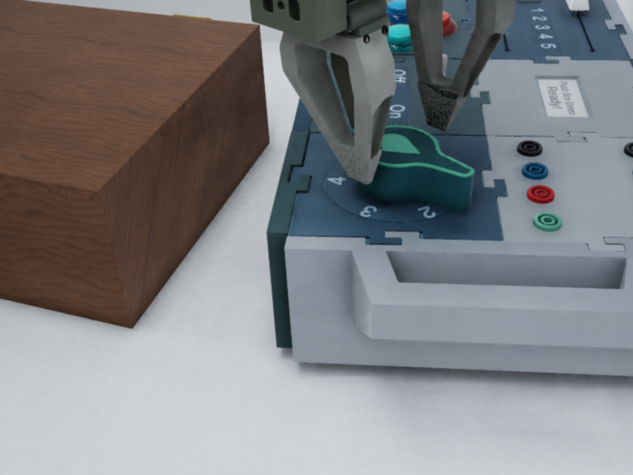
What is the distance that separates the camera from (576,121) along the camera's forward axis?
1.494 feet

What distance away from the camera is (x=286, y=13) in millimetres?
296

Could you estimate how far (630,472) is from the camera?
362 millimetres

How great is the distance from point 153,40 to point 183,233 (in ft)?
0.46

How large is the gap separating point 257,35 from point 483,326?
0.976 ft

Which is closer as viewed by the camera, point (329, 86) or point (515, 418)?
point (329, 86)

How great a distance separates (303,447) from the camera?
38.0cm

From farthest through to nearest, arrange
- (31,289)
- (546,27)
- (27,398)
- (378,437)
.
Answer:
1. (546,27)
2. (31,289)
3. (27,398)
4. (378,437)

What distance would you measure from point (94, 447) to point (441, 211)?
0.20 meters

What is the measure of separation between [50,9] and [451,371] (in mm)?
397

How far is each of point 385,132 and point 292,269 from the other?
0.09 metres

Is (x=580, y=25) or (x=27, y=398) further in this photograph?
(x=580, y=25)

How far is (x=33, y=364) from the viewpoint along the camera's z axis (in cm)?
43.0

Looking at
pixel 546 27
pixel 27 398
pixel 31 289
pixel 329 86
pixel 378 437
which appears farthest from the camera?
pixel 546 27

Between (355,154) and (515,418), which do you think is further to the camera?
(515,418)

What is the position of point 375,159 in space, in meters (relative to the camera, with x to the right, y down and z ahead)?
(0.027, -0.035, 0.361)

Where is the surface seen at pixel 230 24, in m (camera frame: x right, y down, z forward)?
(-0.060, -0.149, 0.550)

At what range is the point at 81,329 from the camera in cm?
45.1

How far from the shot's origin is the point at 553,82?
49.8 centimetres

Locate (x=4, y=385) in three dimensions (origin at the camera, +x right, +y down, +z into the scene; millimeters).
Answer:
(-165, 79, 419)

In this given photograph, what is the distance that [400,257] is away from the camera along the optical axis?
36.4 centimetres

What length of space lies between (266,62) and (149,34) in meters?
0.19

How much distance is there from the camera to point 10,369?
42.8 cm
